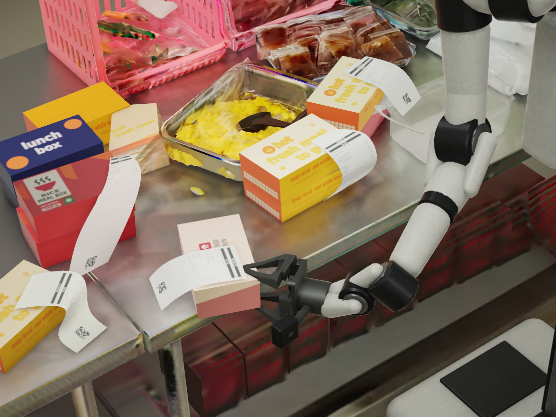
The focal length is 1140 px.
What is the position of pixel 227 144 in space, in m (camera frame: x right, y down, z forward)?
(-0.096, -0.120, 2.163)

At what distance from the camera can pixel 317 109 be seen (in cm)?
215.4

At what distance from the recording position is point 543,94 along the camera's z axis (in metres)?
1.888

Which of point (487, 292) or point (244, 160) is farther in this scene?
point (487, 292)

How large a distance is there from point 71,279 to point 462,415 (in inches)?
39.26

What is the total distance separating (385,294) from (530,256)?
3.887 feet

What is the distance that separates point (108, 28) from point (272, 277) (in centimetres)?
88.6

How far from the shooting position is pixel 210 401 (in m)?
2.439

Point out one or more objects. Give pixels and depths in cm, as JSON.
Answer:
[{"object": "red meal box", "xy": [72, 200], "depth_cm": 192.8}, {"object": "brown sachet", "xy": [333, 51], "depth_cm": 239.4}]

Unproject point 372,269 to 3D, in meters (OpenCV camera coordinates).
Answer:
(0.145, 0.094, 1.762)

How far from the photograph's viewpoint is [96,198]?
6.356 feet

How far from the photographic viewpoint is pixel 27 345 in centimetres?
181.3

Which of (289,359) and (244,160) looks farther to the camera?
(289,359)

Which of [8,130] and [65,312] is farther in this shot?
[8,130]

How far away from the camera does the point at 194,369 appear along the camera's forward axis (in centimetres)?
240.0

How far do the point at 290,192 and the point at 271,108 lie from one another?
33.9 centimetres

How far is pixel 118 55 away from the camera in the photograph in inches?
94.80

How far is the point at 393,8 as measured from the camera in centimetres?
260.4
